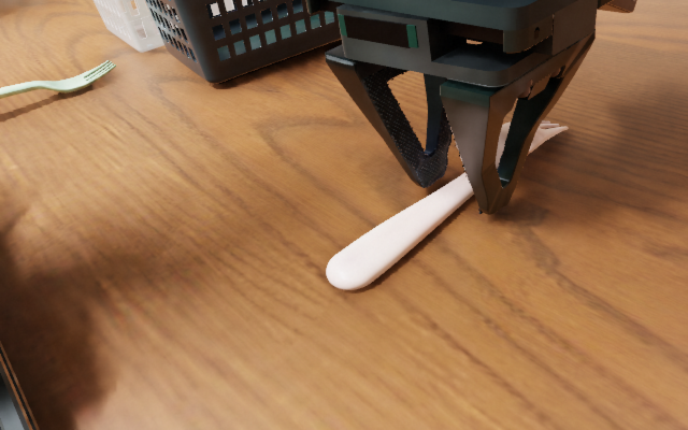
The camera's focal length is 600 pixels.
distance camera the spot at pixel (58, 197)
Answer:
332 millimetres
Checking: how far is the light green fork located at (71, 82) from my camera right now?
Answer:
468 millimetres
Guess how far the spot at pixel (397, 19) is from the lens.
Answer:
202 millimetres
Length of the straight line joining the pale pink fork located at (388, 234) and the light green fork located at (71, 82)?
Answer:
338 millimetres
